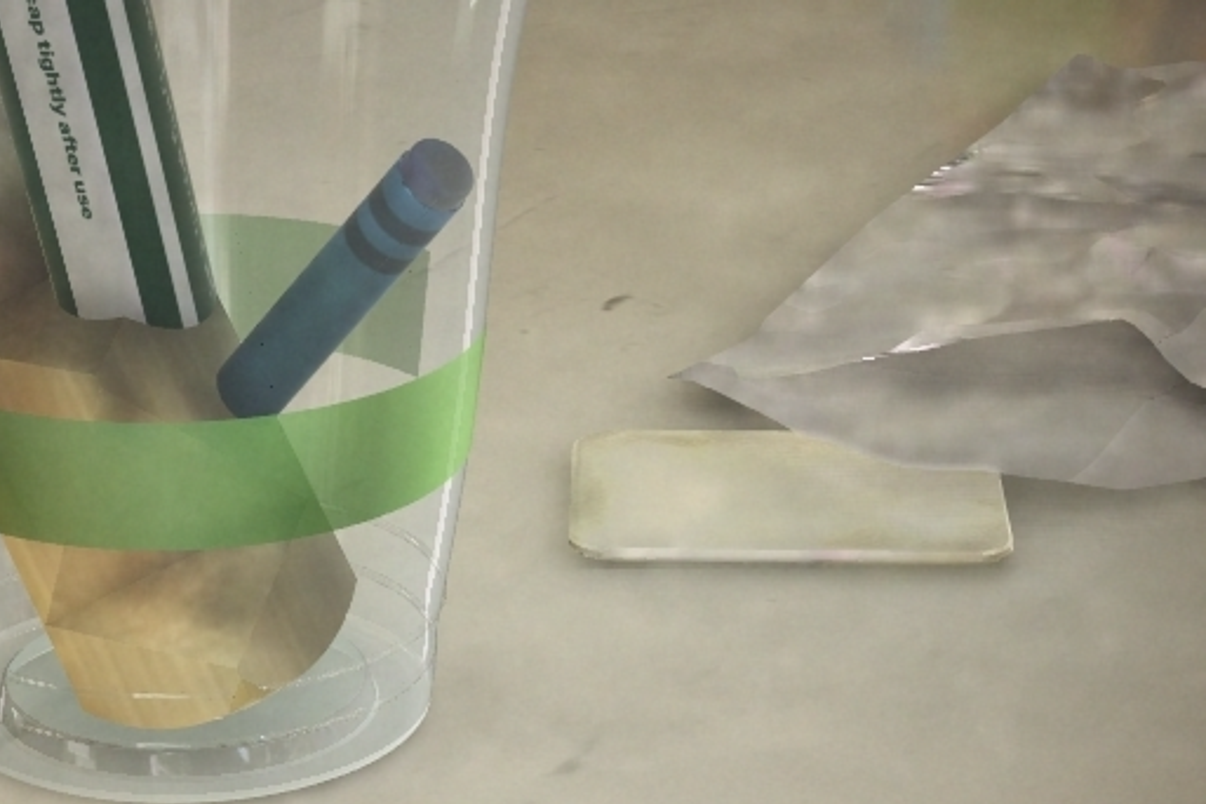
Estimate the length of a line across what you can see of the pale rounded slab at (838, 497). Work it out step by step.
Physical size ≈ 5.1 cm
Opposite edges: (571, 494), (1003, 499)
Size in pixels = √((1003 - 571)² + (499 - 494)²) = 432 px
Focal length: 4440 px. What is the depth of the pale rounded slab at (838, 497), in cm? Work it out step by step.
Distance = focal length × physical size / size in pixels = 4440 × 5.1 / 432 = 52.4 cm
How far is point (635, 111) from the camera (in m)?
0.682
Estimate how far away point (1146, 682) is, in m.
0.483
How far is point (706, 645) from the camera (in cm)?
49.3
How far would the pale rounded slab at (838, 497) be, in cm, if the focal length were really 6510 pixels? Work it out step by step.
Distance = focal length × physical size / size in pixels = 6510 × 5.1 / 432 = 76.9 cm
